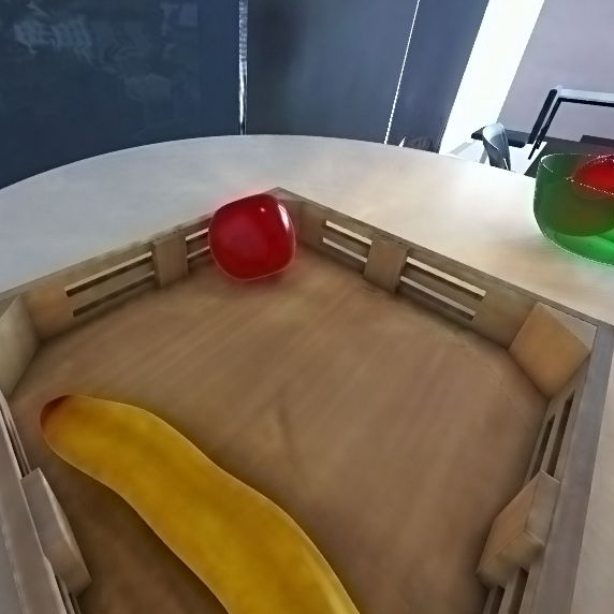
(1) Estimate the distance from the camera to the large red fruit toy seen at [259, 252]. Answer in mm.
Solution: about 268 mm
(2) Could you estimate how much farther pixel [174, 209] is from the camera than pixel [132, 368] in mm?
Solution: about 171 mm
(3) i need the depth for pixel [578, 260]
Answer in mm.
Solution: about 433 mm
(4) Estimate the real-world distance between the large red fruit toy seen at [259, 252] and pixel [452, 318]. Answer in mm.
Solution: about 166 mm
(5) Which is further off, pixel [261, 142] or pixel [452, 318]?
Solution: pixel [261, 142]
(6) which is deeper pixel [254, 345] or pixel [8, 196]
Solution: pixel [8, 196]
